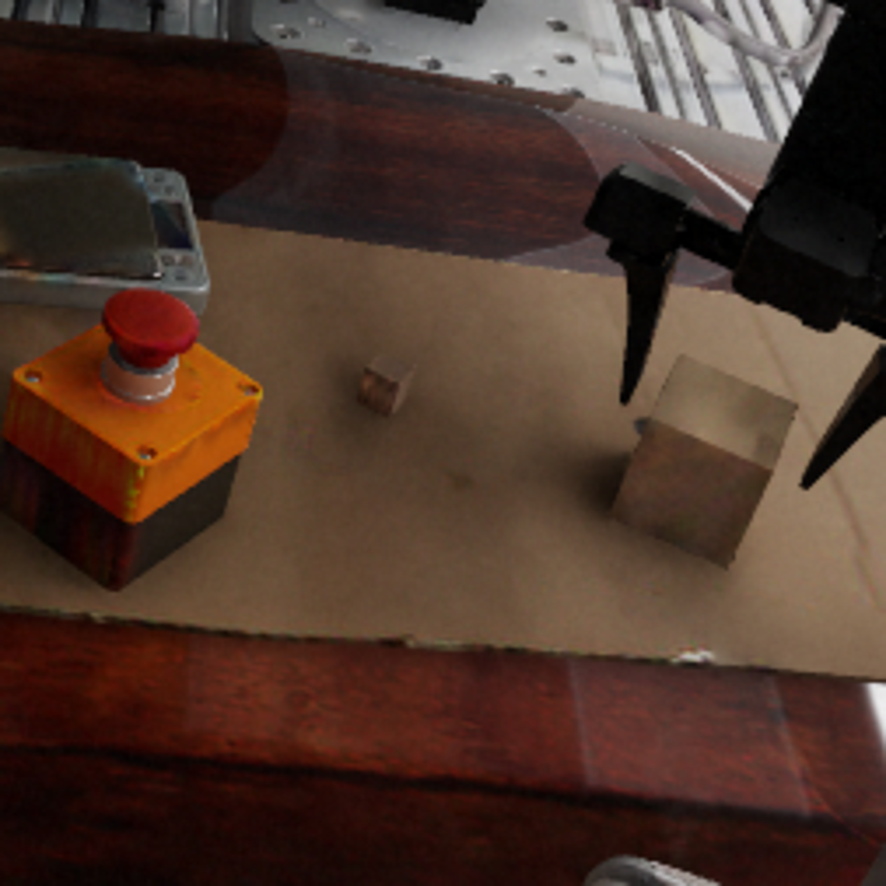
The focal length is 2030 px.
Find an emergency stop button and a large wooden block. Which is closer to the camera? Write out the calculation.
Emergency stop button: pixel (124, 450), depth ~ 77.2 cm
Large wooden block: pixel (702, 506), depth ~ 90.9 cm
Comparison: 77.2 < 90.9
Answer: emergency stop button
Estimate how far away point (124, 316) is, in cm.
78.3
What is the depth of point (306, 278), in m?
1.02
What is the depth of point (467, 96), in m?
1.21
